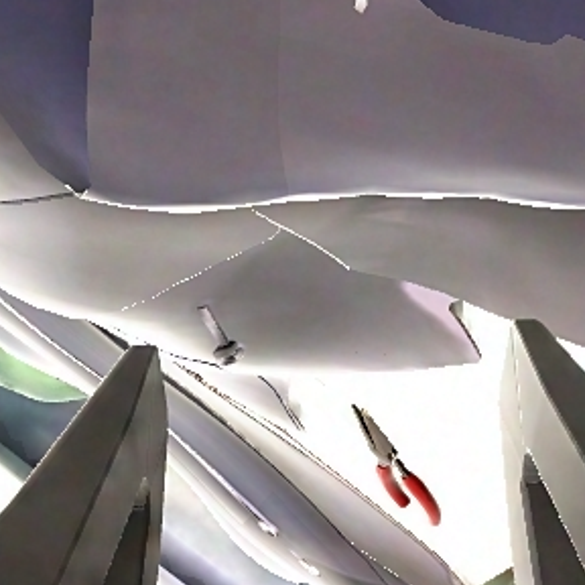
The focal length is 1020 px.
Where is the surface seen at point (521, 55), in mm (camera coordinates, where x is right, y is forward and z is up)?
(44, 192, 45)

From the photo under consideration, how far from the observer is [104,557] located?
9.1 centimetres

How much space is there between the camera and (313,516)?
2.393ft

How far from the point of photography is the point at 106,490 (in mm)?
91

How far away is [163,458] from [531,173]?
13.2 cm

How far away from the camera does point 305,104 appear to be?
211 millimetres

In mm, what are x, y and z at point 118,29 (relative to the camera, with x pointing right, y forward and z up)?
(-33, 192, 50)

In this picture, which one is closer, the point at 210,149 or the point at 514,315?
the point at 210,149

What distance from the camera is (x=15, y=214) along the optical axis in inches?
11.05

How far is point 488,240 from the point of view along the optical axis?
0.292 m

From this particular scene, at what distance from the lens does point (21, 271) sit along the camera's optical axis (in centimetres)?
31.6

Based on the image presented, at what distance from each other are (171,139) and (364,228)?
0.298ft

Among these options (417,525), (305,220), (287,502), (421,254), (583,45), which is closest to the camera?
(583,45)

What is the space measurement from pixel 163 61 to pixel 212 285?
0.145 meters

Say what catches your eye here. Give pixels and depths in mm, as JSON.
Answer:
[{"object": "red handled pliers", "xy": [370, 431], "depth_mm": 527}]

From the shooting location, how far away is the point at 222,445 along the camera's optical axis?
2.449ft

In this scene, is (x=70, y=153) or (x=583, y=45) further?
(x=70, y=153)

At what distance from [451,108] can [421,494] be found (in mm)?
386
